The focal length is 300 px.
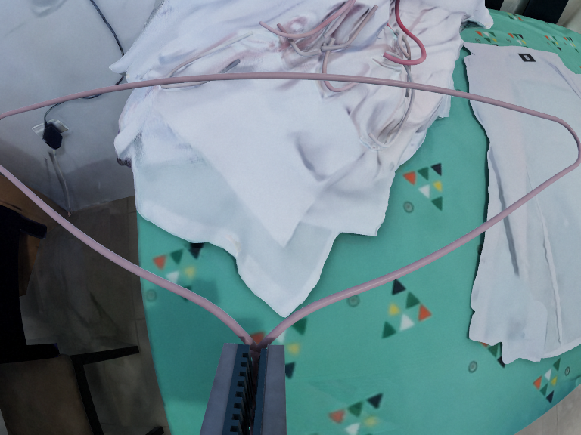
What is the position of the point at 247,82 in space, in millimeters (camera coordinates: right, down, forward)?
(-41, -129, 262)

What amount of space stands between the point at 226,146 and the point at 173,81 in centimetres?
14.3

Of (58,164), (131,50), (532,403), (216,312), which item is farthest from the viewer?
(58,164)

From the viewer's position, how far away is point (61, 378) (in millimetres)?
579

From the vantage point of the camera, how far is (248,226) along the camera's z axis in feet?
0.979

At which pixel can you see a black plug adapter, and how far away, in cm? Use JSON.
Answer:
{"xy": [56, 137], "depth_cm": 69.3}

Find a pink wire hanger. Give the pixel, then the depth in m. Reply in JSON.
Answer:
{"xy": [523, 200], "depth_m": 0.119}

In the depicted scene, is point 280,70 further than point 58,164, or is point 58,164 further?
point 58,164

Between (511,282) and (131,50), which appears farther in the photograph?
(131,50)

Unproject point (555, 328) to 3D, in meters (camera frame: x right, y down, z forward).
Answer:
(0.365, 0.154, 0.273)

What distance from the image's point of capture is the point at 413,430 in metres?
0.252

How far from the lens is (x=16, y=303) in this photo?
525 mm

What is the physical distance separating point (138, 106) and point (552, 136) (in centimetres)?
64.8

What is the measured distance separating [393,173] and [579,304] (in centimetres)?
36.4

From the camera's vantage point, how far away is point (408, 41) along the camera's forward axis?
288 mm

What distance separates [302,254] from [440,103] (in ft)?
0.850

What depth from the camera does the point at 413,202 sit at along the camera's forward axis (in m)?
0.333

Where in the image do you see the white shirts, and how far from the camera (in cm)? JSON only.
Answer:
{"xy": [243, 20], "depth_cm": 26.5}

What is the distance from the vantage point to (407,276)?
30.6 cm

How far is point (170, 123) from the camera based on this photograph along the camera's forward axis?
25.6cm
